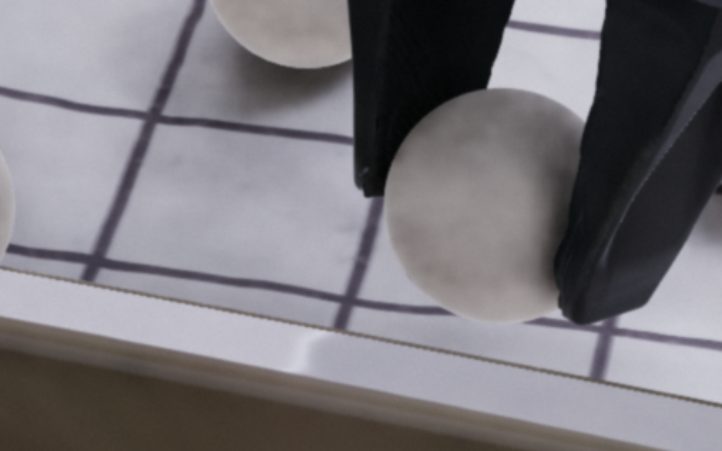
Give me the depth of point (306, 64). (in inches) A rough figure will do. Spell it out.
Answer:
twenty-five inches
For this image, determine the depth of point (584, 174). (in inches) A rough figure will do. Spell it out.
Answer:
twenty-one inches
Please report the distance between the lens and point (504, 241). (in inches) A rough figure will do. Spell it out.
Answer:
twenty-two inches
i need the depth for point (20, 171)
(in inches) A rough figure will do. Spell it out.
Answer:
twenty-five inches
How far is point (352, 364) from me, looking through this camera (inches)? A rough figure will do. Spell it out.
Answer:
nineteen inches
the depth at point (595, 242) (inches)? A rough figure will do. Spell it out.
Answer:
twenty-one inches
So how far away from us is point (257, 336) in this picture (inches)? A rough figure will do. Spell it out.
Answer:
nineteen inches
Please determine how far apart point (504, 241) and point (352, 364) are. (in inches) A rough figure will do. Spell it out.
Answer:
three inches
